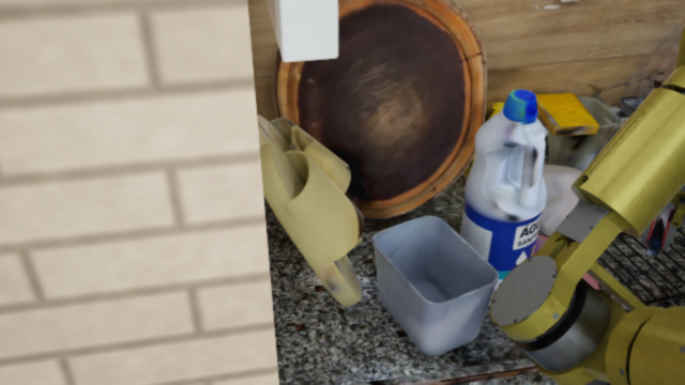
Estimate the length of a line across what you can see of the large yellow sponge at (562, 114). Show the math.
Real size ≈ 8.2 cm
Opposite edges: (540, 115), (589, 113)
Apparent size = √((589 - 540)² + (115 - 113)²) = 49 px
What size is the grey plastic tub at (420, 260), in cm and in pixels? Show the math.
Real size ≈ 18.3 cm
Opposite edges: (391, 226), (477, 334)
Apparent size = √((477 - 391)² + (334 - 226)²) = 138 px
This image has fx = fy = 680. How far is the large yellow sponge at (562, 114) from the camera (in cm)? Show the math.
Distance = focal length × real size / apparent size = 680 × 8.2 / 49 = 113.8 cm
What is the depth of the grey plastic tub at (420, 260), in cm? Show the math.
Distance = focal length × real size / apparent size = 680 × 18.3 / 138 = 90.2 cm
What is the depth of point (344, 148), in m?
1.055
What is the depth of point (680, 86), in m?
0.532
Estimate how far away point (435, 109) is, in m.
1.067
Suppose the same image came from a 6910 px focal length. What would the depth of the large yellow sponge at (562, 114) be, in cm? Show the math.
Distance = focal length × real size / apparent size = 6910 × 8.2 / 49 = 1156.4 cm
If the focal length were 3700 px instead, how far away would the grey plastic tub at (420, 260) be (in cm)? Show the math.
Distance = focal length × real size / apparent size = 3700 × 18.3 / 138 = 490.7 cm
